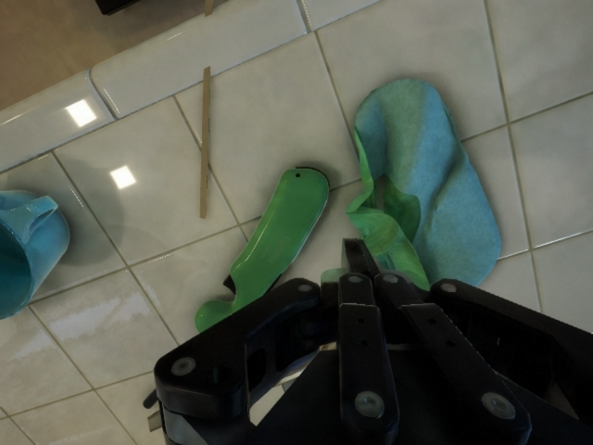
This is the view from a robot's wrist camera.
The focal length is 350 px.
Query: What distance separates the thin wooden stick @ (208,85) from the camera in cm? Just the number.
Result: 25.4
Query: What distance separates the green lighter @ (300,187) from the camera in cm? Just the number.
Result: 26.0
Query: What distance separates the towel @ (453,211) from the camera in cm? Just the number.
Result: 26.7
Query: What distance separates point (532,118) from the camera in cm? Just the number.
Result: 25.9
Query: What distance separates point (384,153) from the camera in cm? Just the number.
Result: 26.5
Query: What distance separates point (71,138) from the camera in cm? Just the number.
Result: 27.1
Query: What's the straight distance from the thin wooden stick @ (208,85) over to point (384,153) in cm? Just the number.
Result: 14.1
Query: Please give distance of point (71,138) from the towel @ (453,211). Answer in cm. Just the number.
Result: 30.2
